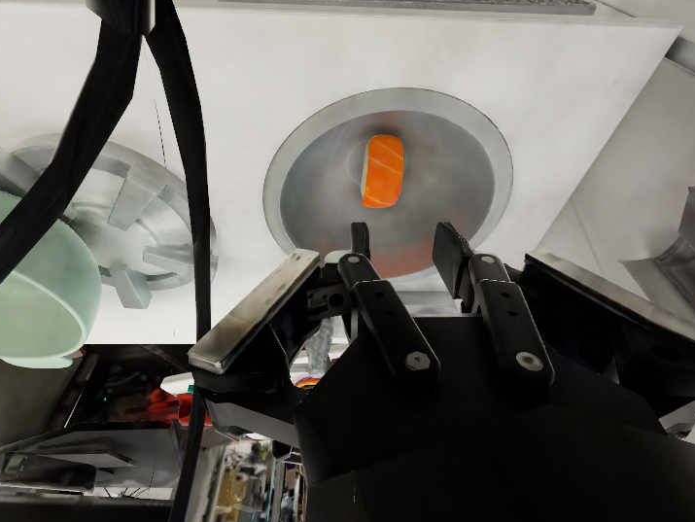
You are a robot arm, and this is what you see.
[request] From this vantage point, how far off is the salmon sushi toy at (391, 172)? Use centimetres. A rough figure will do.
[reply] 24 centimetres.
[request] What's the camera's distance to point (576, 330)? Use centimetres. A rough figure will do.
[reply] 11 centimetres.
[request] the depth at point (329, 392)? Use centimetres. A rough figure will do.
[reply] 8 centimetres.
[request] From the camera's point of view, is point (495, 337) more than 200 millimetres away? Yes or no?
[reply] No.
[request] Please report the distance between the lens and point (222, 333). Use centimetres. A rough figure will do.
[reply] 9 centimetres.
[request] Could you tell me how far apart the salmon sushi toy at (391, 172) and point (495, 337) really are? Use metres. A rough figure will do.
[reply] 0.18 metres.
